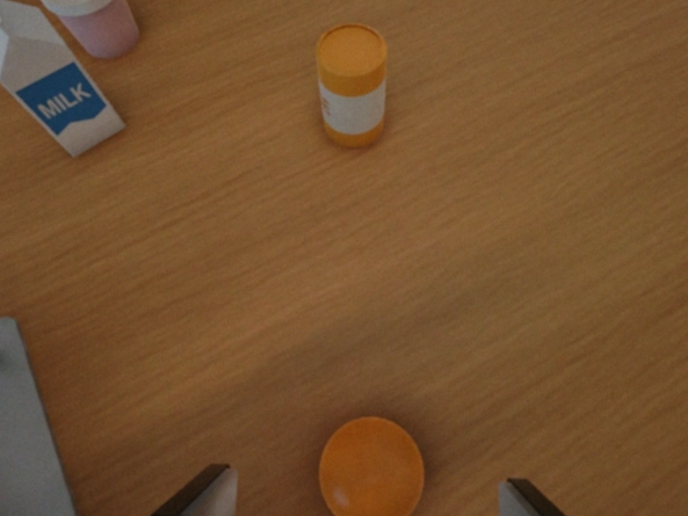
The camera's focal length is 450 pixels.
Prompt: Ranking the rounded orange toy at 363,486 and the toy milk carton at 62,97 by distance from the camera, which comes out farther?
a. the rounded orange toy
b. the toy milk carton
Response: b.

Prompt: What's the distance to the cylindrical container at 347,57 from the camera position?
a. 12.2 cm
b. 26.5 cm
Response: b.

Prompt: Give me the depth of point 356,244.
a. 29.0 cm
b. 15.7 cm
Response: a.

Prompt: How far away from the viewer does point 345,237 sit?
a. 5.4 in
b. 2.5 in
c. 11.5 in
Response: c.

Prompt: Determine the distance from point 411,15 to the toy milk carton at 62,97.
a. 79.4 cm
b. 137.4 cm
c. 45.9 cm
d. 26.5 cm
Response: d.

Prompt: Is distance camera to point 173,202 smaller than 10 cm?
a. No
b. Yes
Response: a.

